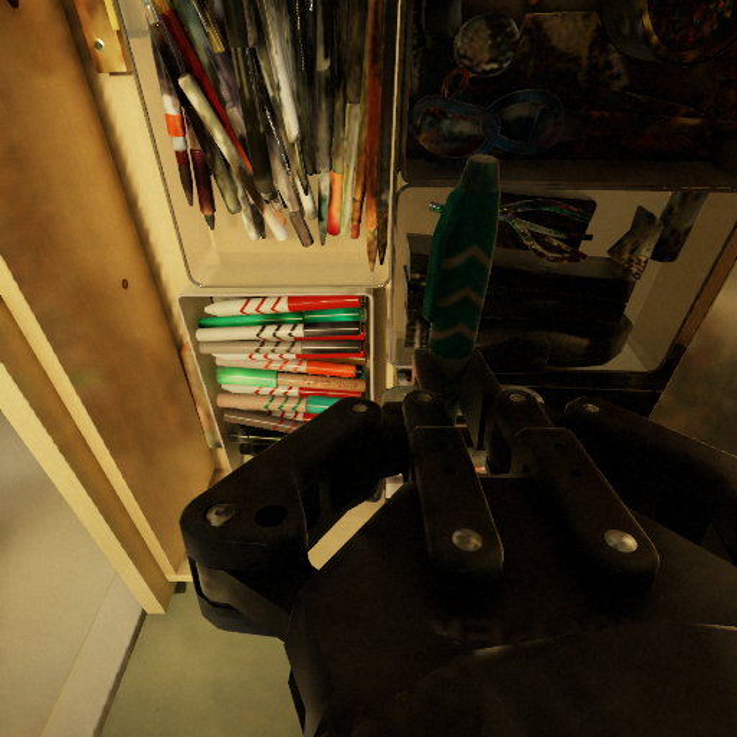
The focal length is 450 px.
Q: Which is farther out, the dark pen at (x=174, y=56) or point (x=301, y=451)?
A: The dark pen at (x=174, y=56)
Q: Guess how far point (x=377, y=118) is from the lens. Report lengths in millimeters. Write numbers in words.
A: Two hundred sixty-six millimetres
Q: What's the range from the camera to point (x=160, y=272) in millimeters? Write numbers in words.
A: Three hundred eighty-five millimetres
Q: How far does point (x=678, y=446) lie from the point of view of this shot in millimeters? Write numbers in words.
A: One hundred five millimetres
Q: camera to point (x=488, y=291) distance pls
Report lengths in millimeters. Write numbers in words.
A: Three hundred forty-three millimetres
Q: Compute the depth of point (x=161, y=219) in camera coordinates. Report lengths in millimeters. Write numbers in words.
A: Three hundred fifty-five millimetres
